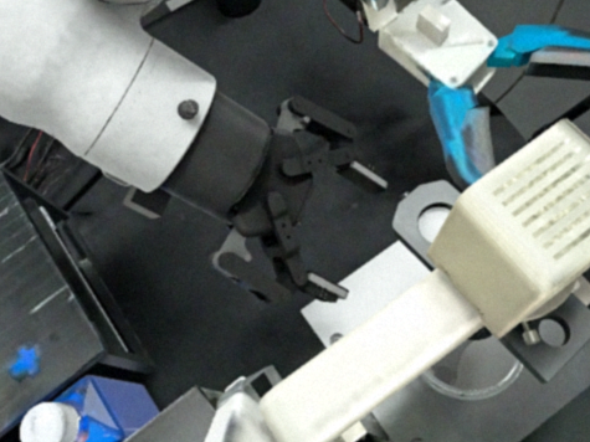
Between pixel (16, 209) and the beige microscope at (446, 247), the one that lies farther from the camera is pixel (16, 209).
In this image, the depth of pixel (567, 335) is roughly 0.304 meters.
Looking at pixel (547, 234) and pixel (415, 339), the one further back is pixel (415, 339).
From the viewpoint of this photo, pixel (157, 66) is 0.318 meters away.
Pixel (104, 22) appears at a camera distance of 0.314 meters.
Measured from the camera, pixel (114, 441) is 0.505 meters away.
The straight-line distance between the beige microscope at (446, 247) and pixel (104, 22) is 0.226 meters.
